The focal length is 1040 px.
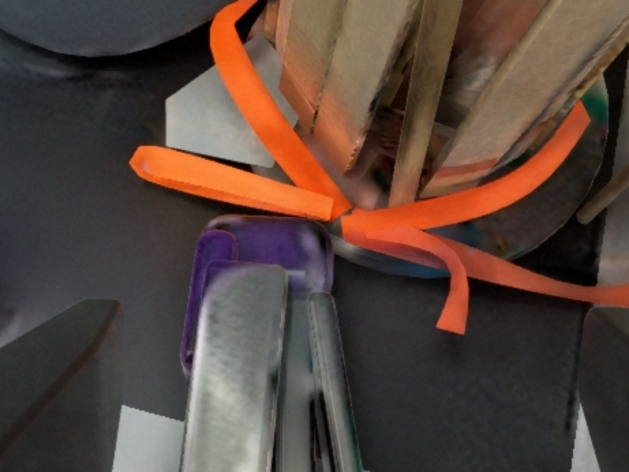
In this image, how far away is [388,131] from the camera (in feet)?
0.58

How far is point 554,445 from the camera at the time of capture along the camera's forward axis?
18.2cm

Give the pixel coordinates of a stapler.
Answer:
[231, 336]

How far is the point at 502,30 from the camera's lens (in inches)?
7.86

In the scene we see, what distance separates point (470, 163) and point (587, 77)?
0.02 metres

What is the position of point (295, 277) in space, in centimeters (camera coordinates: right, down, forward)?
(-0.3, 0.7, 17.2)

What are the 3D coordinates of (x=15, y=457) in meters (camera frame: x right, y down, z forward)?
(-0.021, 0.016, 0.074)

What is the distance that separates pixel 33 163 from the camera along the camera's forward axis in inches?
7.60

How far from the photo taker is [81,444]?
0.297ft

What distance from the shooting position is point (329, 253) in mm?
176

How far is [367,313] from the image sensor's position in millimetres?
188

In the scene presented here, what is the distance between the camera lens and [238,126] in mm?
189

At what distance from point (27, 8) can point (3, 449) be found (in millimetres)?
137
